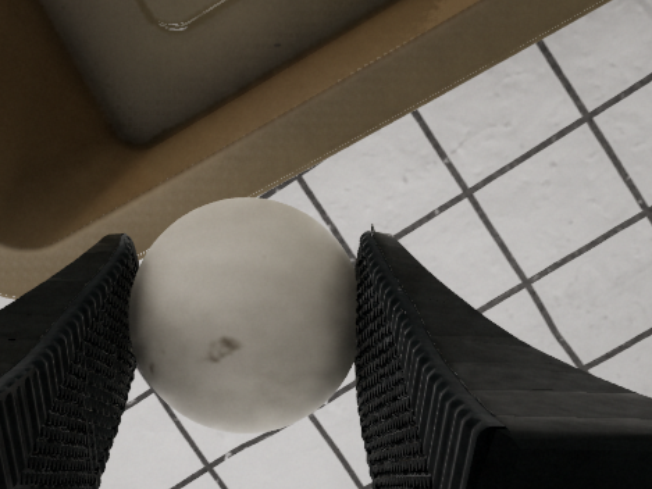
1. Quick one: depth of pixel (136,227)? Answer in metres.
Approx. 0.17 meters
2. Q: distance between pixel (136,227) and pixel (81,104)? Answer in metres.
Approx. 0.10 meters
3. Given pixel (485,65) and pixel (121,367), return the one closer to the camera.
Pixel (121,367)
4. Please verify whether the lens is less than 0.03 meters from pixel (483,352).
No
